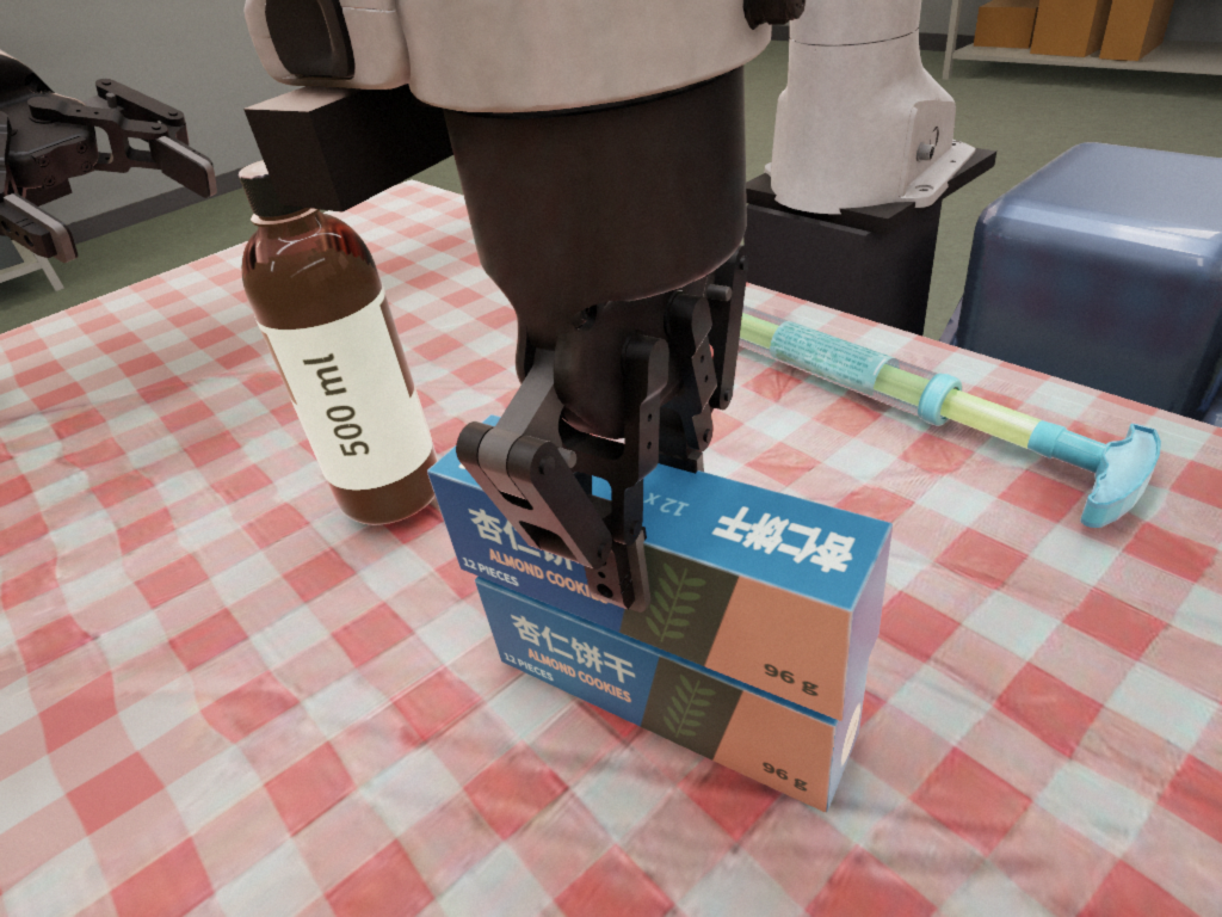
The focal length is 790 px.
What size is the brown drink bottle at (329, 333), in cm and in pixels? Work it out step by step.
True span ≈ 17.7 cm
Edges: (287, 214), (396, 521)
Apparent span = √((396 - 287)² + (521 - 214)²) = 326 px
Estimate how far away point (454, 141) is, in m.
0.191
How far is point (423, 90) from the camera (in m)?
0.175
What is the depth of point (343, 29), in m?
0.184
